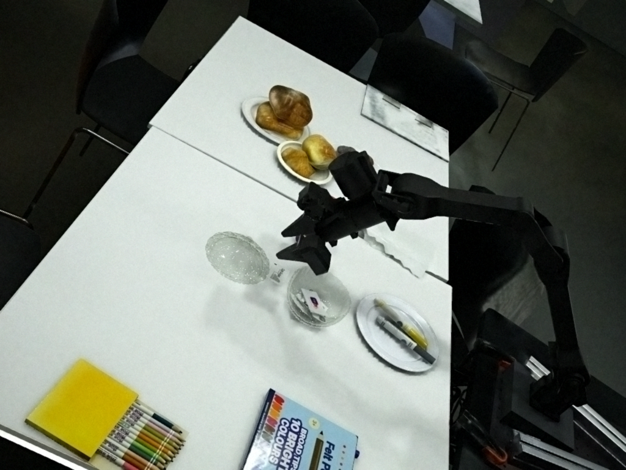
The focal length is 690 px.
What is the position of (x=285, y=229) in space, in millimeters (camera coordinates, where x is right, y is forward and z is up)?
(-50, 1255, 10)

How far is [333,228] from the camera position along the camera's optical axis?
3.834 feet

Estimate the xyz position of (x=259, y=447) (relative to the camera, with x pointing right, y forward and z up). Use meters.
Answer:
(-0.078, 1.000, -0.309)

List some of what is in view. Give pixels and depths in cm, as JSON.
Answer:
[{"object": "golden bread", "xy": [321, 149], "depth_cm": 157.6}, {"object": "clear glass dish", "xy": [220, 247], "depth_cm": 126.1}, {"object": "yellow pencil pack", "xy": [77, 396], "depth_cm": 93.0}, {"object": "brown pastries", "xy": [282, 106], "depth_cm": 163.1}, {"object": "glass container", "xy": [305, 277], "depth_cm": 129.7}]

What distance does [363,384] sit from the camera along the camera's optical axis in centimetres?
121.5

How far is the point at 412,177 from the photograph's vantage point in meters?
1.135

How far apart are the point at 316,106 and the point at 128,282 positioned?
92.0 centimetres

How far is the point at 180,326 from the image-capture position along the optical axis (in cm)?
111.2

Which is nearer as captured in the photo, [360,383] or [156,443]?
[156,443]

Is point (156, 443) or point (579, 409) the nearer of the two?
point (156, 443)

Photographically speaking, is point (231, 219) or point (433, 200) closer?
point (433, 200)

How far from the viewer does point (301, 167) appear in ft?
5.170

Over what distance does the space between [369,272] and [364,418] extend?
14.92 inches

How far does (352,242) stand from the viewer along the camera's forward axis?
4.931ft

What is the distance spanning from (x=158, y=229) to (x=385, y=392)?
50.4 cm

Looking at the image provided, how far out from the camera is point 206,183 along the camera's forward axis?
1.406m

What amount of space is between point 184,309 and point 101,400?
0.777 feet

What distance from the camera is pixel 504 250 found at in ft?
6.201
